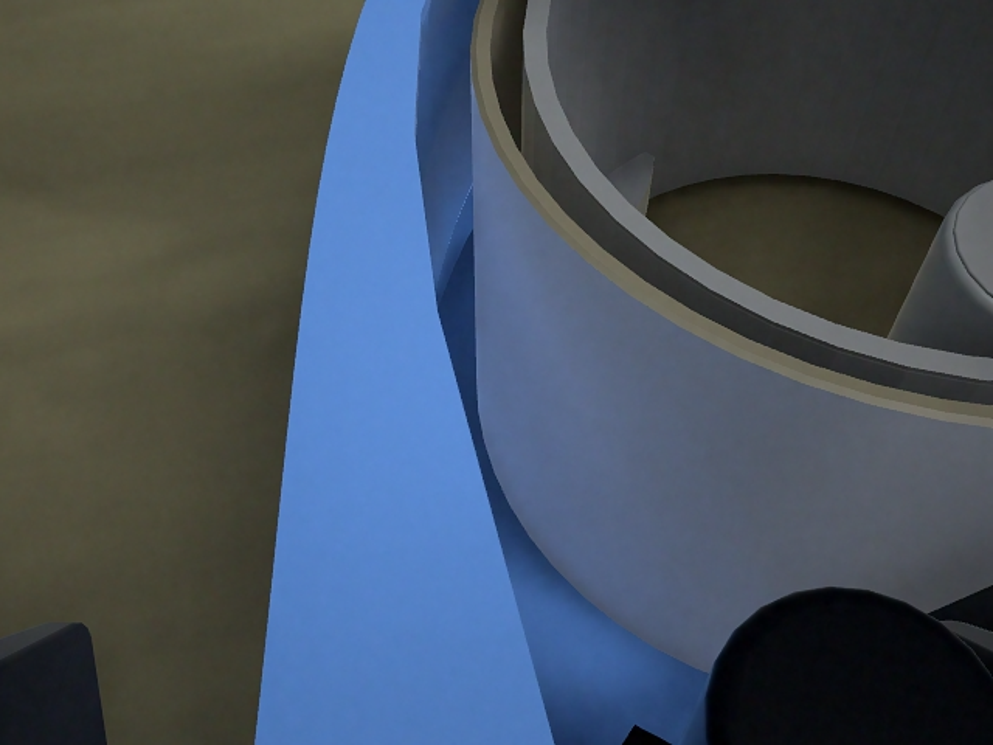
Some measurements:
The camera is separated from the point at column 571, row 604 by 112 millimetres.
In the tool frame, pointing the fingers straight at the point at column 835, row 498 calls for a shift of 24 millimetres right and 12 millimetres up.
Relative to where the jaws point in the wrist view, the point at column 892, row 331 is 21 millimetres up.
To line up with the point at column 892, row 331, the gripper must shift right.
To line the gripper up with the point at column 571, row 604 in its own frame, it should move 7 millimetres right and 14 millimetres down.
